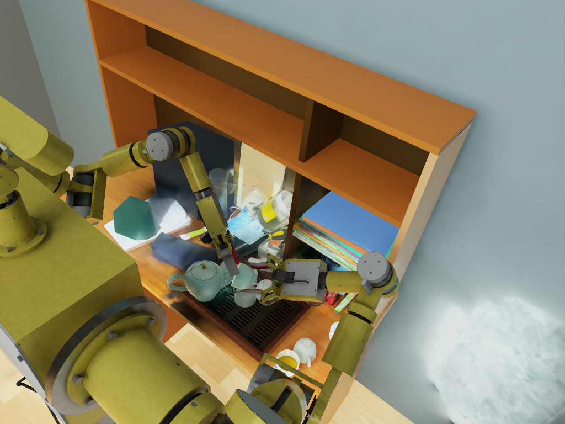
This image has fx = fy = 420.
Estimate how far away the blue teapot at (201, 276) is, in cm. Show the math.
True size ≈ 10.6 cm
Opposite edges: (193, 295), (208, 260)
Size in the image = √((208 − 193)² + (295 − 260)²) = 38 px
Distance = focal length × true size ÷ size in the image = 420 × 10.6 ÷ 38 = 117.2 cm
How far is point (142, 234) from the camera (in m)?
1.378
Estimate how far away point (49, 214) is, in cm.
61.5
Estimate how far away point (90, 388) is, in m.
0.517
